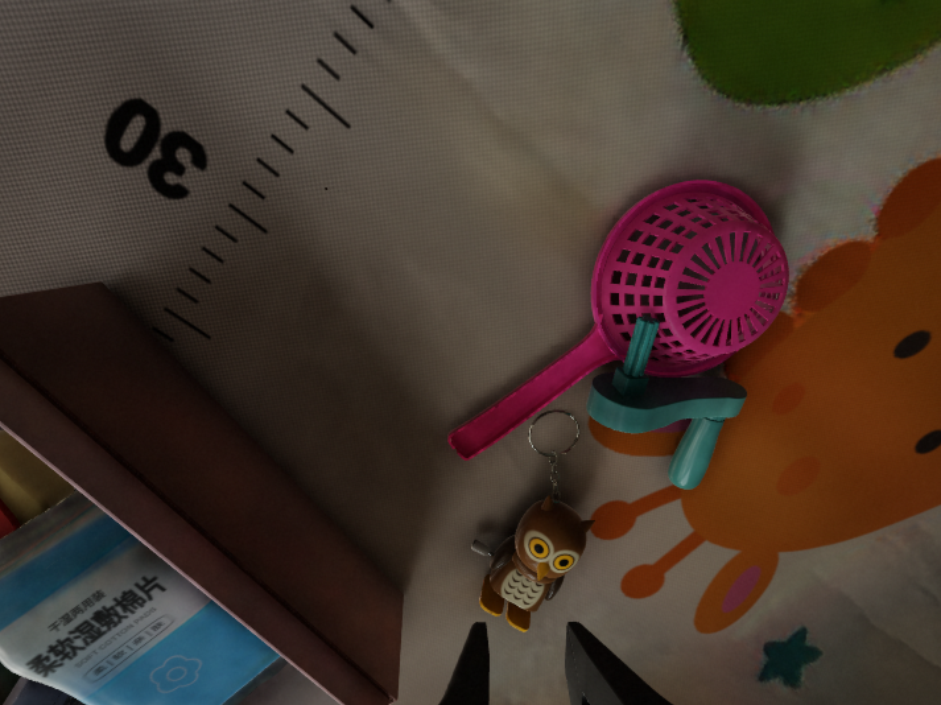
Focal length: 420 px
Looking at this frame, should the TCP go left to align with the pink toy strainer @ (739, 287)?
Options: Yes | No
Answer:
No
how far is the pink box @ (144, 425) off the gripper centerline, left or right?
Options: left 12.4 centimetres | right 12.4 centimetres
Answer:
left 12.4 centimetres
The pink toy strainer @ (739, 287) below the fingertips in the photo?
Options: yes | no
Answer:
no
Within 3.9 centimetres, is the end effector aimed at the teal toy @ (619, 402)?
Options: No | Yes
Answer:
No
